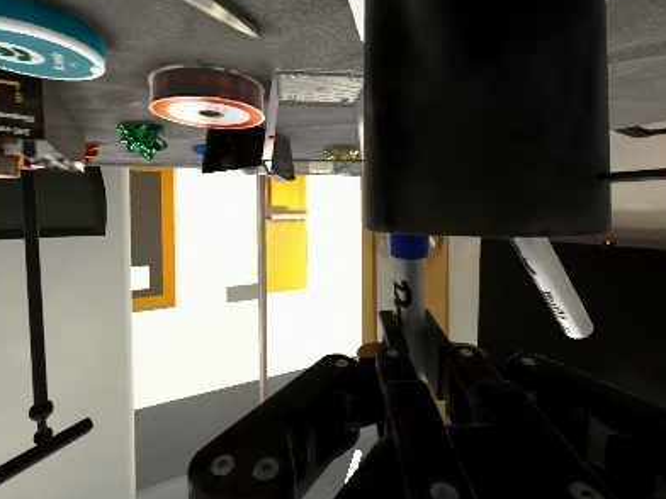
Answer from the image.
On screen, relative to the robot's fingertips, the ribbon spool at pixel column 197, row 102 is higher.
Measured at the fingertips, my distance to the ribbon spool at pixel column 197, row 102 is 9.3 inches.
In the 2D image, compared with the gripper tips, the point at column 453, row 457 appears lower.
